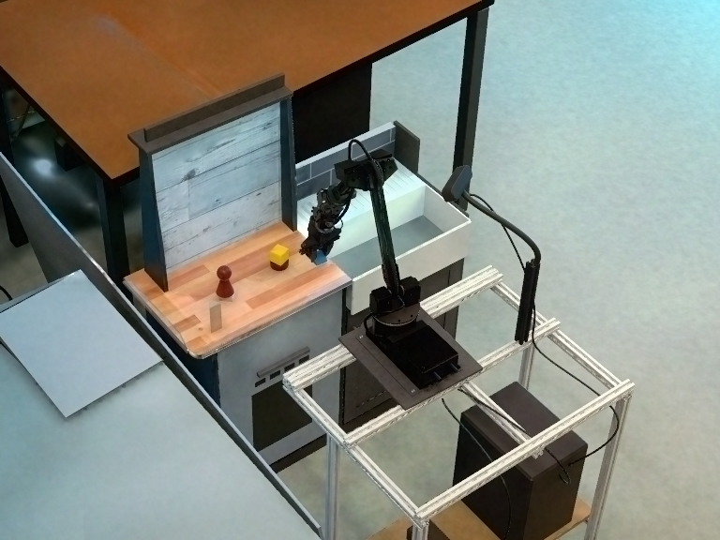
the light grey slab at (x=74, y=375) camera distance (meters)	2.5
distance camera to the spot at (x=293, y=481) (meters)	3.2
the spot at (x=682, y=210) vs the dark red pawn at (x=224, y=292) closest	dark red pawn at (x=224, y=292)
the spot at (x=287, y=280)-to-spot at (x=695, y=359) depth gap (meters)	0.6
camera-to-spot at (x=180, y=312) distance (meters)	2.8
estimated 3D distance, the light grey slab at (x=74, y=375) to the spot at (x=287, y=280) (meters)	0.6
